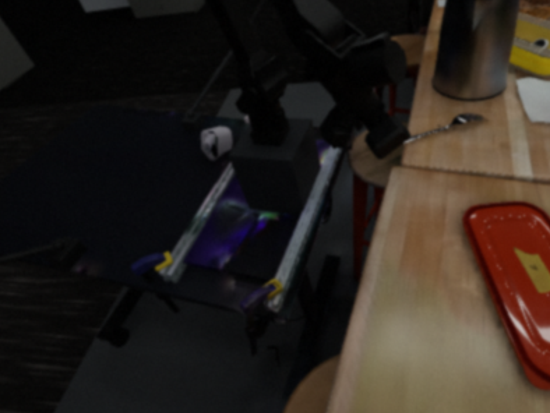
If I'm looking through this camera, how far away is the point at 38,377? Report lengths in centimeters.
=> ~162.3 centimetres
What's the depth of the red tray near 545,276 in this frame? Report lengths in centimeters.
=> ~40.2 centimetres
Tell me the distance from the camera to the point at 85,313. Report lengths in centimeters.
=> ~177.7 centimetres
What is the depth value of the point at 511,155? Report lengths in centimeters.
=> ~55.0 centimetres
